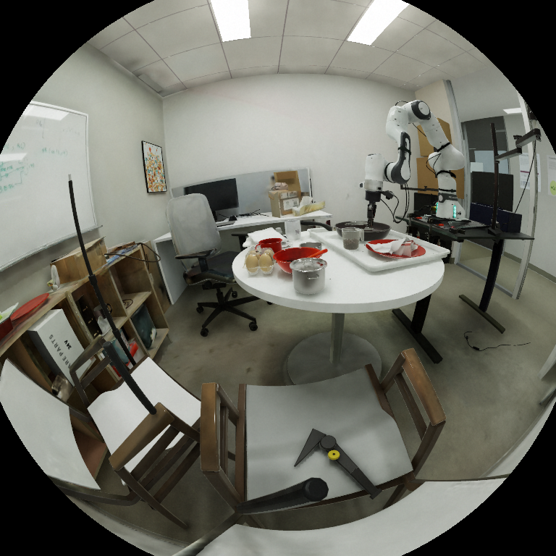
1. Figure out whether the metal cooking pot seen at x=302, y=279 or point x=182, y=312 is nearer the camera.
the metal cooking pot seen at x=302, y=279
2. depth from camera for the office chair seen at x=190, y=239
approx. 1594 millimeters
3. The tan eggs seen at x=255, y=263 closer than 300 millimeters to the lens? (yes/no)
no
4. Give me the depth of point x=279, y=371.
approx. 1175 millimeters
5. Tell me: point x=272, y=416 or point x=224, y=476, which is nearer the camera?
point x=224, y=476
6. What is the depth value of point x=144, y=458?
approx. 288 millimeters
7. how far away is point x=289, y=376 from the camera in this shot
approx. 1130 millimeters
